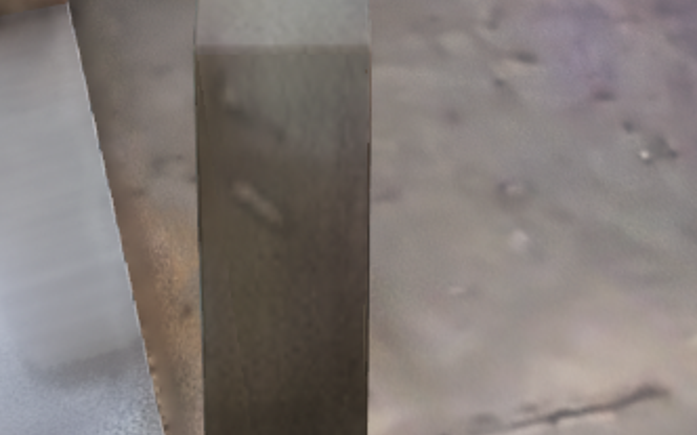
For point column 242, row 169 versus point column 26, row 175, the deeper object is point column 26, row 175.
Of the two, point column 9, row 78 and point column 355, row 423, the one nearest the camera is point column 355, row 423.
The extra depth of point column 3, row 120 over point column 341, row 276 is 0.213 metres.
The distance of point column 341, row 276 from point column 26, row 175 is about 0.229 metres.
